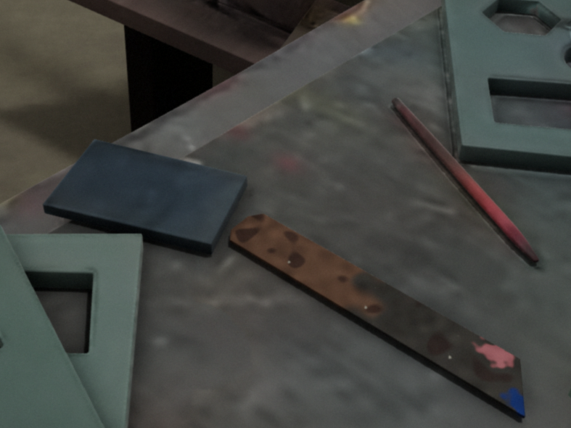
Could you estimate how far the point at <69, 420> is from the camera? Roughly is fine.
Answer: 24 cm
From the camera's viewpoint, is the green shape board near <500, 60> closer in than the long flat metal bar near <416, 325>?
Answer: No
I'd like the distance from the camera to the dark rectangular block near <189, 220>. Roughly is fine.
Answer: 32 cm
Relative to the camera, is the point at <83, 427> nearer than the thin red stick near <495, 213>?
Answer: Yes
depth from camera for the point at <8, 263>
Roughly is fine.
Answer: 28 cm
